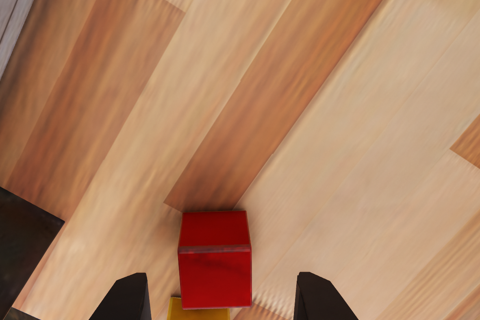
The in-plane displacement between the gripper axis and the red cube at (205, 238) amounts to 0.7 centimetres left and 1.3 centimetres up.
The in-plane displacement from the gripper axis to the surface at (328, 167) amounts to 4.5 centimetres right and 3.2 centimetres up.
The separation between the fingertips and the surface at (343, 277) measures 7.4 centimetres.
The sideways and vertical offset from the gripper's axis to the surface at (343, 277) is 5.7 centimetres right and 2.5 centimetres down.
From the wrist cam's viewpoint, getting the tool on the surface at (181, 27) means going up.
